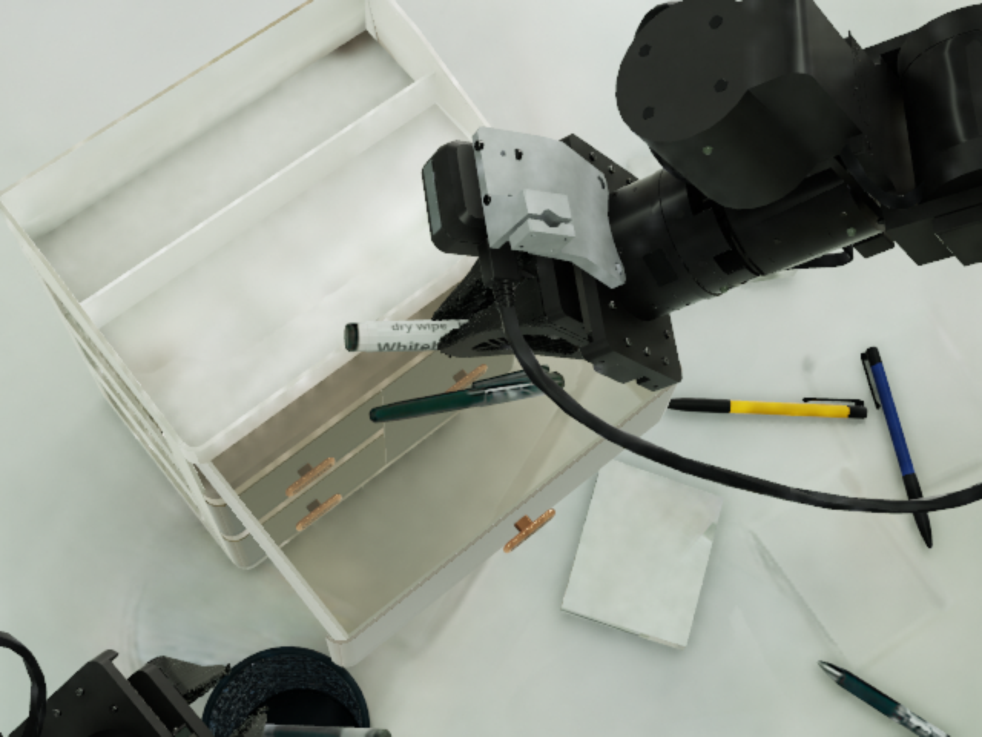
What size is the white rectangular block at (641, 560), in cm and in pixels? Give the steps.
Actual size ≈ 10.1 cm
Edges: (622, 630), (664, 477)
Size in the image = √((664 − 622)² + (630 − 477)²) = 159 px
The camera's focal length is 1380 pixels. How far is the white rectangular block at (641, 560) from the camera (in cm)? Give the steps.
Depth = focal length × actual size ÷ size in the image = 1380 × 10.1 ÷ 159 = 87.7 cm
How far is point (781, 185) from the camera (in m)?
0.503
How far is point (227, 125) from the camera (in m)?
0.729
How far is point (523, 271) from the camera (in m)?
0.623
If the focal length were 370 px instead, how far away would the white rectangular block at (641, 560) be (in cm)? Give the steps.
Depth = focal length × actual size ÷ size in the image = 370 × 10.1 ÷ 159 = 23.5 cm
